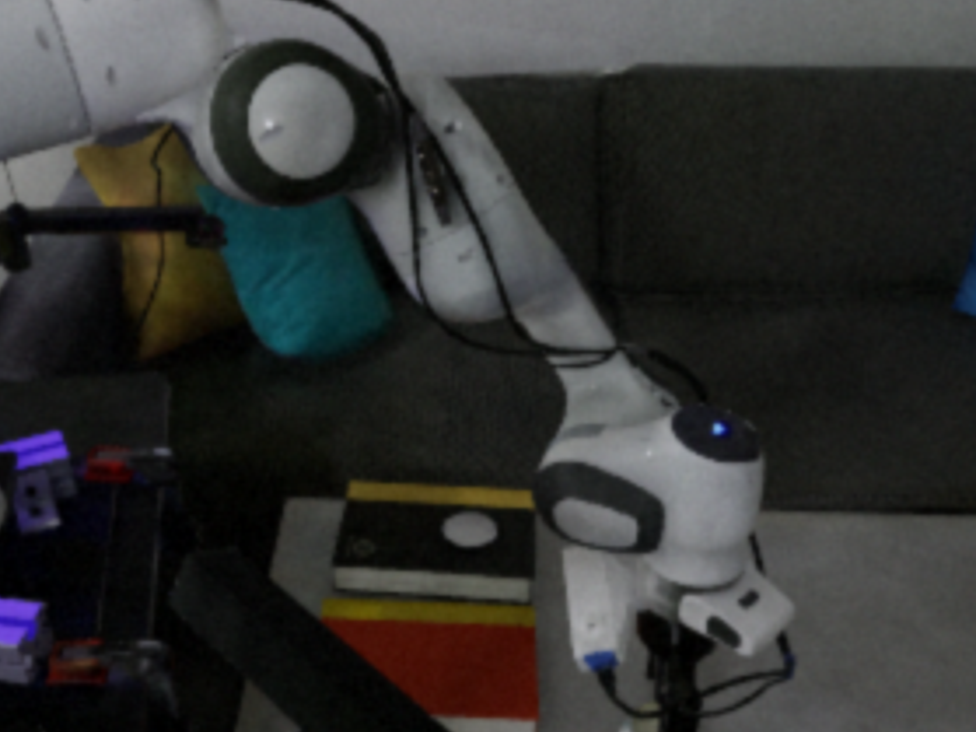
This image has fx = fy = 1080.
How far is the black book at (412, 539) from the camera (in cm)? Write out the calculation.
Physical span ≈ 23.7 cm
Edge pixels: (339, 534), (534, 548)
Span in pixels = √((534 − 339)² + (548 − 534)²) = 196 px
Distance = focal length × physical span ÷ span in pixels = 1080 × 23.7 ÷ 196 = 130.6 cm
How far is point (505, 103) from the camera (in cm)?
173.5
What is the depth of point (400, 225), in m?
0.78
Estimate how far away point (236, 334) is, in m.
1.79
